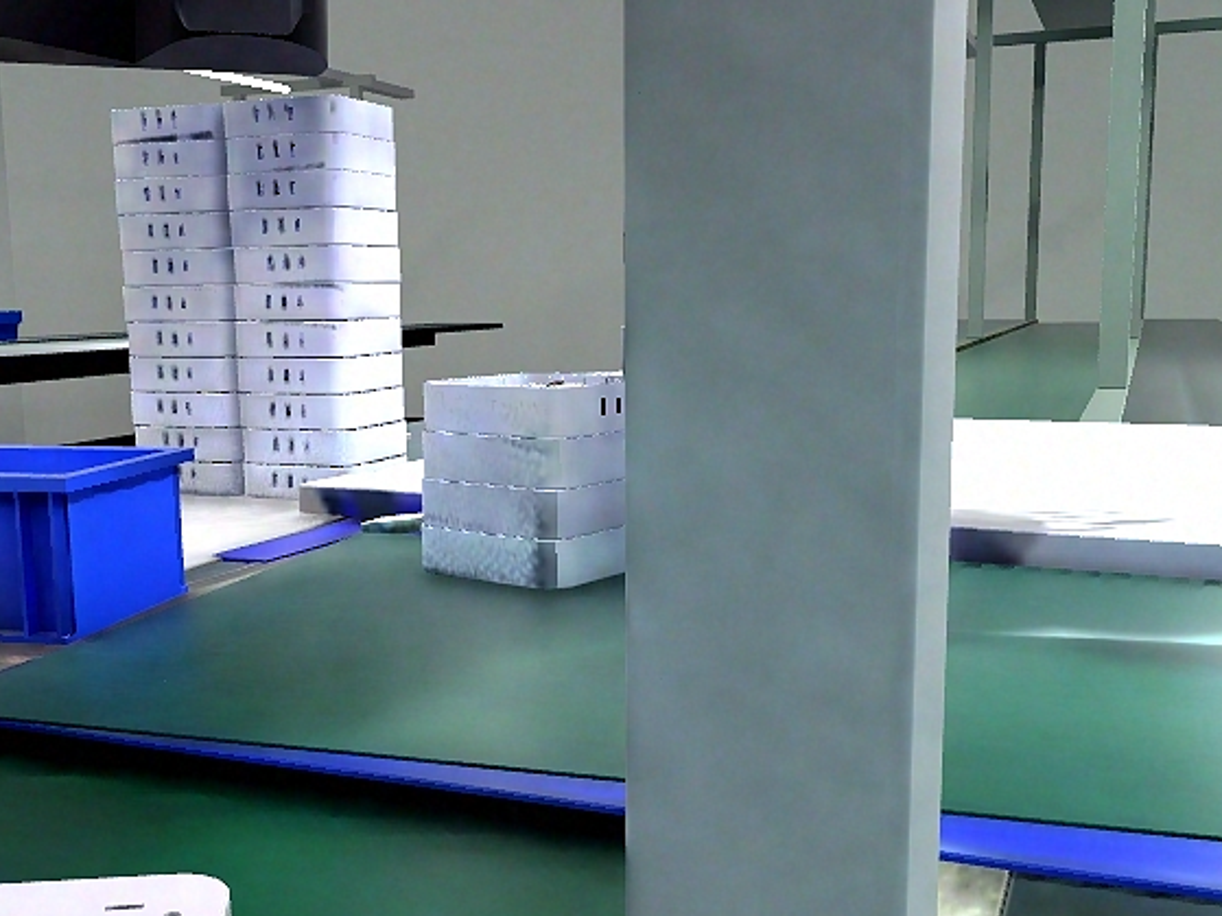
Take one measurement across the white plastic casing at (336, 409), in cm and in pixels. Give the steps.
Physical size ≈ 12.0 cm
Opposite edges: (240, 412), (403, 407)
Size in the image = sqrt((403 - 240)^2 + (412 - 407)^2) = 163 px
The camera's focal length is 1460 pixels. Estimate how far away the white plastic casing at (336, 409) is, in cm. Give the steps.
Distance = focal length * physical size / size in the image = 1460 * 12.0 / 163 = 107.5 cm
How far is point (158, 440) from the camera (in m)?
1.074
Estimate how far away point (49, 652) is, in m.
0.613
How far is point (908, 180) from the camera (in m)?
0.171
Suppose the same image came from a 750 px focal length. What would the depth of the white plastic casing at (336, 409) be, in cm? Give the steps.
Distance = focal length * physical size / size in the image = 750 * 12.0 / 163 = 55.2 cm
